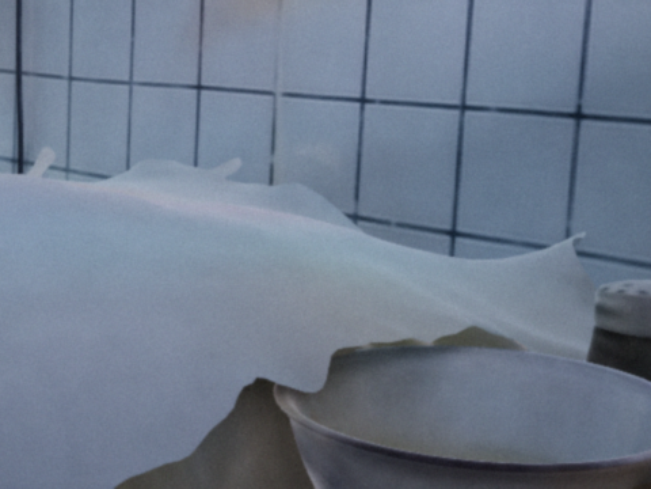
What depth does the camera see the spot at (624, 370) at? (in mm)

440mm

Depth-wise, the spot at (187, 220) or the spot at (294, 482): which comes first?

the spot at (294, 482)

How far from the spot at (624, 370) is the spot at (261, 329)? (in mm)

161mm

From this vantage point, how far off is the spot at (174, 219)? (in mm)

451mm

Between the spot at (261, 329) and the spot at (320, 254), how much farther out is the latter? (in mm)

87mm

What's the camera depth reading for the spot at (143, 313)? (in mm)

373mm

